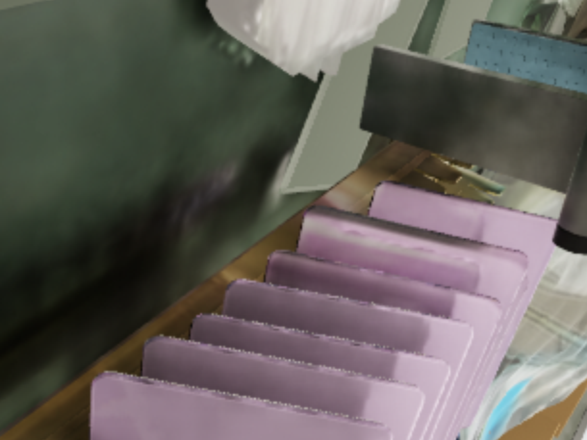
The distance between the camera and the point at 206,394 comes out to 5.5 inches.
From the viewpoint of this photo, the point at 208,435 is 5.7 inches away.
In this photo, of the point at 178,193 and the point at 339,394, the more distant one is the point at 178,193.
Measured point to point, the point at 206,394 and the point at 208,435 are 0.4 inches apart.
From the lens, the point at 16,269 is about 6.5 inches away.
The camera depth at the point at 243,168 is 9.3 inches.
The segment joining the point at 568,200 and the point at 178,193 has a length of 3.7 inches.
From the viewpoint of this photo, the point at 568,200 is 7.4 inches away.
